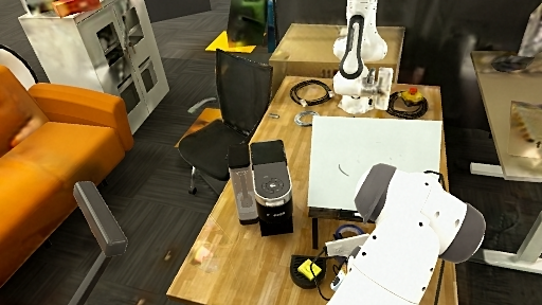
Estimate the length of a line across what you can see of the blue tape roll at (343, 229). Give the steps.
True size: about 8.7 cm
Edge pixels: (335, 233), (359, 228)
Size in pixels = sqrt((359 - 335)^2 + (233 - 228)^2) = 25 px
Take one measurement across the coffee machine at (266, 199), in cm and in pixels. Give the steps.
True size: about 35.5 cm
Edge pixels: (266, 141), (266, 236)
Size in pixels = 236 - 141 = 95 px
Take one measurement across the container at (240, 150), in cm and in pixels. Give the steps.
True size: about 7.7 cm
Edge pixels: (227, 157), (249, 155)
Size in pixels = sqrt((249 - 227)^2 + (157 - 155)^2) = 22 px
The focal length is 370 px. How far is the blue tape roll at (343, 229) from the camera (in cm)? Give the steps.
Distance from the camera = focal length * true size / size in pixels = 370 * 8.7 / 25 = 128.8 cm
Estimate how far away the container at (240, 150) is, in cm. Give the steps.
Distance from the camera = focal length * true size / size in pixels = 370 * 7.7 / 22 = 129.5 cm
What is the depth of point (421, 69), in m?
2.756
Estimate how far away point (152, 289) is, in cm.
209.7
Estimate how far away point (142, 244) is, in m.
2.354
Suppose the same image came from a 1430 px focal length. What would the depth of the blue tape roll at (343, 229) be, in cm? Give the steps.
Distance from the camera = focal length * true size / size in pixels = 1430 * 8.7 / 25 = 497.6 cm
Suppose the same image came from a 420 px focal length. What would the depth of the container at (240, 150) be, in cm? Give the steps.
Distance from the camera = focal length * true size / size in pixels = 420 * 7.7 / 22 = 147.0 cm
